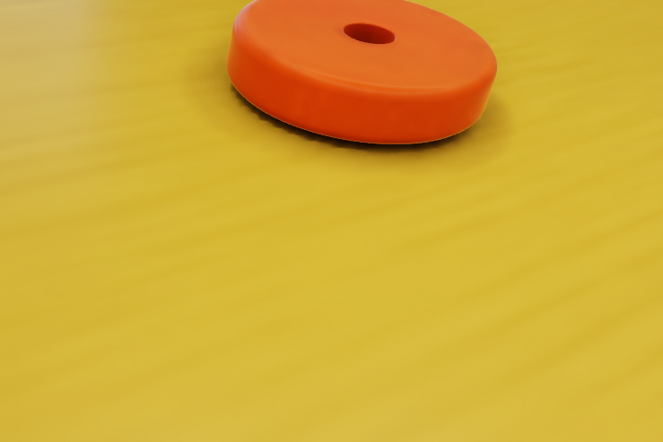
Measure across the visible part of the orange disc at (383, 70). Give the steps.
True span ≈ 3.5 cm
Edges: (229, 42), (491, 90)
Apparent span = √((491 − 229)² + (90 − 42)²) = 266 px
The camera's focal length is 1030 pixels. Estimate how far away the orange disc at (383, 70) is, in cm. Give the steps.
Depth = focal length × true span ÷ apparent span = 1030 × 3.5 ÷ 266 = 13.6 cm
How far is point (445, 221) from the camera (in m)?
0.121
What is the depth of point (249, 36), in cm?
13.5
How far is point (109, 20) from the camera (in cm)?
15.4
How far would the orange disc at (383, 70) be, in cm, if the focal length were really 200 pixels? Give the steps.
Depth = focal length × true span ÷ apparent span = 200 × 3.5 ÷ 266 = 2.6 cm
